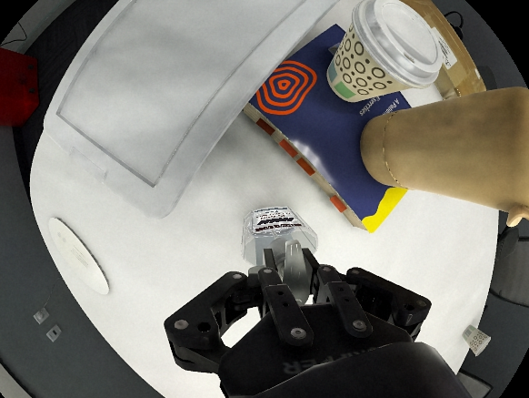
- Relative to my gripper, is the white storage box lid at [146, 55] on the left or the right?
- Left.
- How far in front of the end effector tip, along its axis, is the white storage box lid at [146, 55]? Report lengths in cm.
- 1.3 cm.
- To center the gripper's aim on the white storage box lid at [146, 55], which vertical direction in the camera picture?
- Up.
